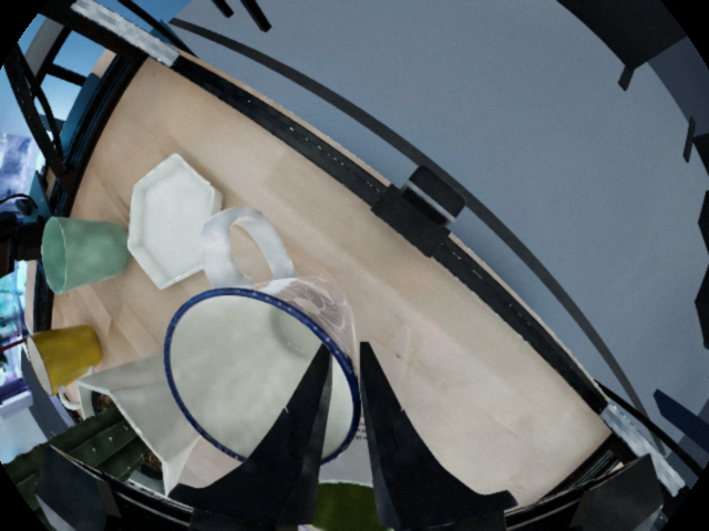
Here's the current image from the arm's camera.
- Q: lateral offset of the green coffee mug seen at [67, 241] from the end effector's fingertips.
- Left by 280 millimetres
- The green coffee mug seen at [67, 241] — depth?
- 170 millimetres
